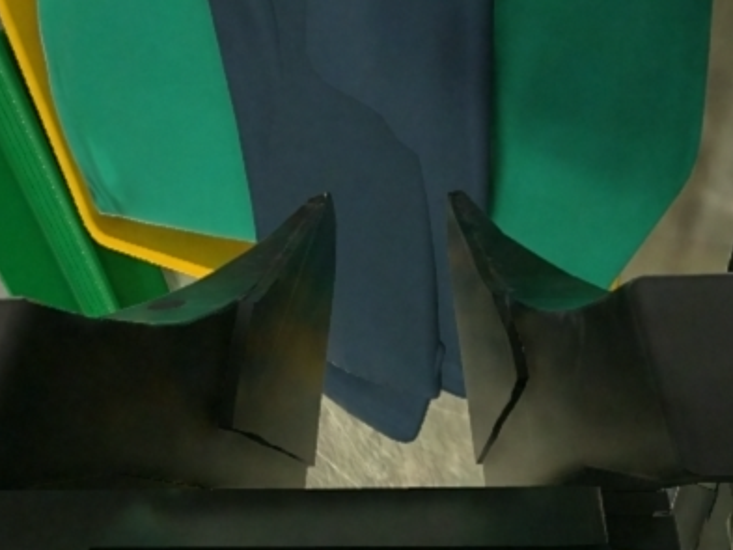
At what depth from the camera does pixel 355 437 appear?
0.431 meters

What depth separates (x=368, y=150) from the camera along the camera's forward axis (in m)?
0.199

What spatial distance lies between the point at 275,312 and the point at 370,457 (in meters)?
0.372

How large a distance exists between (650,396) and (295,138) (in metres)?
0.205

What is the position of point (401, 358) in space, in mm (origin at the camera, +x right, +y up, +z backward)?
(17, -38, -226)

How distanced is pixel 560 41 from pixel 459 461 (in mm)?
299

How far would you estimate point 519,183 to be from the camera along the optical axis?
16.5 centimetres

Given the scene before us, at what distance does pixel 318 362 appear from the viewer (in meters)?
0.127

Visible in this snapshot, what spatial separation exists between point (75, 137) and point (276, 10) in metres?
0.209

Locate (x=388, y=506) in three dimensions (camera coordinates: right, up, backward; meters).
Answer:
(0.001, -0.013, -0.028)

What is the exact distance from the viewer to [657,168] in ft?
0.450

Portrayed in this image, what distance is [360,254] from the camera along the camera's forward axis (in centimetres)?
21.9

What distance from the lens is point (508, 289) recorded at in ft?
0.259

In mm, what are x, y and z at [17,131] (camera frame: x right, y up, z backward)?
(-342, 139, -545)

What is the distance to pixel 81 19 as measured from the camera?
0.296 m

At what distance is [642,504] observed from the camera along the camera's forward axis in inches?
2.80

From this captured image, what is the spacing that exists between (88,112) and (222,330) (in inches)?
11.97
